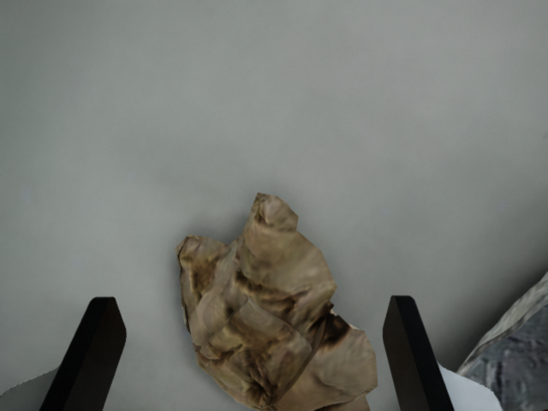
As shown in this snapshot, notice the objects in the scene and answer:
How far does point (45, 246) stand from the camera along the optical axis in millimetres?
214

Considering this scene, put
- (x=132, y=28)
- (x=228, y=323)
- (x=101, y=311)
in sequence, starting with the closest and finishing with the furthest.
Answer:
1. (x=101, y=311)
2. (x=228, y=323)
3. (x=132, y=28)

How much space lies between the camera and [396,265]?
0.709ft

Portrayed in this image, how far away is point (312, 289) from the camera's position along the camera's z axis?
177 millimetres

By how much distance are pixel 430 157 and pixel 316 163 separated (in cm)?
6.0

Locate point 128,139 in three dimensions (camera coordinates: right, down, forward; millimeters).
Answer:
(-76, -35, 209)

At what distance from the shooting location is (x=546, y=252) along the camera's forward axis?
216mm

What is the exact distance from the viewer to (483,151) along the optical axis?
0.691 feet

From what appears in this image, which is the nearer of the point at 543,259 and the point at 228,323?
the point at 228,323

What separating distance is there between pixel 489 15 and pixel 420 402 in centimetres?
19.4

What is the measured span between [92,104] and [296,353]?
159 mm

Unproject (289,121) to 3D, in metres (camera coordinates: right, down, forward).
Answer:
(0.008, -0.044, 0.209)

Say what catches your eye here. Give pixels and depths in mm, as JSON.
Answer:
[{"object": "crumpled brown paper", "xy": [286, 308], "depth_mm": 177}]

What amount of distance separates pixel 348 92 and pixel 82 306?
183 mm

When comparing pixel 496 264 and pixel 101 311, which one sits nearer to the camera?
pixel 101 311

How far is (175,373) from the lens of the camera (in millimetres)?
221

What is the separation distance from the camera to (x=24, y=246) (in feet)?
0.703

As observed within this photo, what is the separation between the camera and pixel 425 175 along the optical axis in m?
0.212
